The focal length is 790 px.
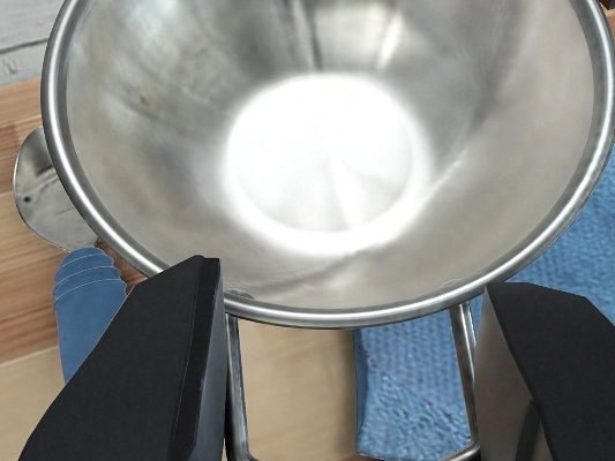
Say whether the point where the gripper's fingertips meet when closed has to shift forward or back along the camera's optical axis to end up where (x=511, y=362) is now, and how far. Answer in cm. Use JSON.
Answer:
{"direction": "back", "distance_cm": 2.1}

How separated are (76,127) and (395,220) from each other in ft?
0.194

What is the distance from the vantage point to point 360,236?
0.146 meters

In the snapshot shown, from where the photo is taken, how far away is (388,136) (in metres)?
0.157

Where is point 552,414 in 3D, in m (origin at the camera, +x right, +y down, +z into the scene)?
(0.023, 0.017, 0.075)

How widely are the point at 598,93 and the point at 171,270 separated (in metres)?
0.075

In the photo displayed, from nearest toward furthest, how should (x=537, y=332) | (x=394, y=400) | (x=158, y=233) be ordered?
1. (x=537, y=332)
2. (x=158, y=233)
3. (x=394, y=400)

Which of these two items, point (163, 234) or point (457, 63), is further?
point (457, 63)

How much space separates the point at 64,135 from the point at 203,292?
0.046 metres

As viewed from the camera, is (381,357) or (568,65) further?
(381,357)

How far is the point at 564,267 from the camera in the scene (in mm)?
222

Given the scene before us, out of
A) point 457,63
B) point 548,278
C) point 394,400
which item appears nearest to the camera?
point 457,63

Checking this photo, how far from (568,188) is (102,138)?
7.8 centimetres

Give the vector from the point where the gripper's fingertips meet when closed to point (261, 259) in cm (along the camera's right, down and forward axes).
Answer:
(-1.4, -0.9, 3.5)

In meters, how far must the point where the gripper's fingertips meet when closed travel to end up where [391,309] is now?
0.007

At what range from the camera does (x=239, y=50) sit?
16.3 centimetres

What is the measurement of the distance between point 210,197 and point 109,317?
68 millimetres

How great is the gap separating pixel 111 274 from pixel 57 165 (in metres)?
0.097

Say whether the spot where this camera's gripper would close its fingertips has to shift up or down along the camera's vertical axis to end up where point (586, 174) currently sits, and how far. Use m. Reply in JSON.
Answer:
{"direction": "up", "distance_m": 0.023}

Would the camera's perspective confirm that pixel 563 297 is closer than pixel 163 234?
Yes

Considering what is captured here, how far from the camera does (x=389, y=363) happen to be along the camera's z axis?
203 mm

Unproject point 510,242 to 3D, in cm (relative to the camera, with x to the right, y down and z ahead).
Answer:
(3.2, 0.2, 12.7)

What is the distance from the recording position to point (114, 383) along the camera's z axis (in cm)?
7.8

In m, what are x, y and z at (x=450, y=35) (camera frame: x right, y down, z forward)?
(0.029, -0.039, 0.160)

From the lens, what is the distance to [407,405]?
0.196 meters

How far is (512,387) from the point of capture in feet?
0.278

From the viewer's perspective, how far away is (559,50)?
0.141 metres
